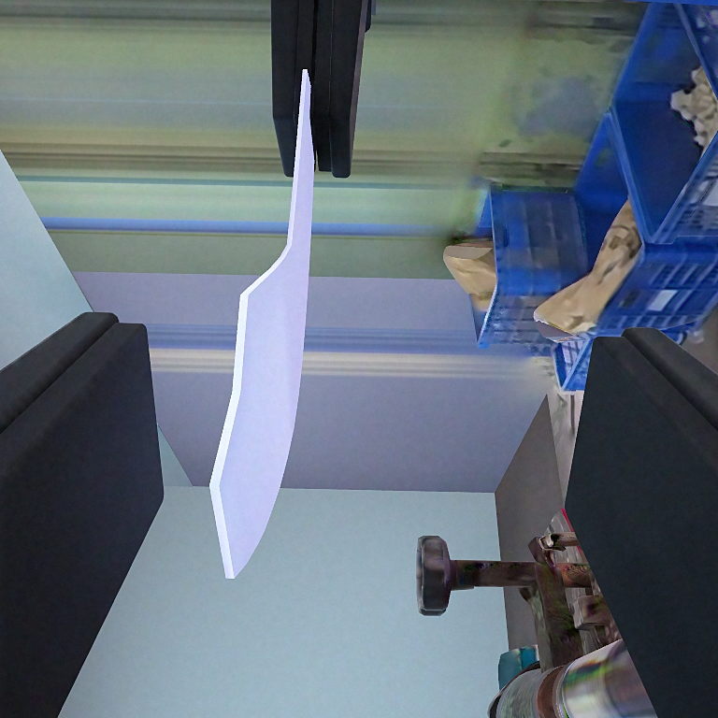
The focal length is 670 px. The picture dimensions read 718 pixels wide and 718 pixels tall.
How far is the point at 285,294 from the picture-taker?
9.6 cm

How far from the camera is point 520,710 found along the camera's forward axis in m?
0.36

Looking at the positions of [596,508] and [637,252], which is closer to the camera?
[596,508]

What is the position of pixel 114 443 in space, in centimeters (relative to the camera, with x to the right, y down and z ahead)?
(-2.3, 0.8, 6.2)

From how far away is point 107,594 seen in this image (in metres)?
0.06

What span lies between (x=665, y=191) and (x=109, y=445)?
6.582 feet

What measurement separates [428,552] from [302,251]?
283mm

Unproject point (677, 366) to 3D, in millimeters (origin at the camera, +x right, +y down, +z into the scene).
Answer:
(29, 1, 61)

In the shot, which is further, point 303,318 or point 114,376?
point 303,318

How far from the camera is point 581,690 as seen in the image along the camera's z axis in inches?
11.18

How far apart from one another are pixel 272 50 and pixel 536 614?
0.34 metres

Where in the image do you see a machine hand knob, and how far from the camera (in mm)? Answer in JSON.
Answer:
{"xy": [430, 588], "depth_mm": 363}

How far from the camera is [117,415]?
0.206ft

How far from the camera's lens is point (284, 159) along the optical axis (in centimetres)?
14.5

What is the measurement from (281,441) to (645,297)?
1941mm

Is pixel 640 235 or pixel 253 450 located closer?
pixel 253 450

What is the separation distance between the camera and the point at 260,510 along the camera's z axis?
0.07 meters

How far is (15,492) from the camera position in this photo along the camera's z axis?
44 mm
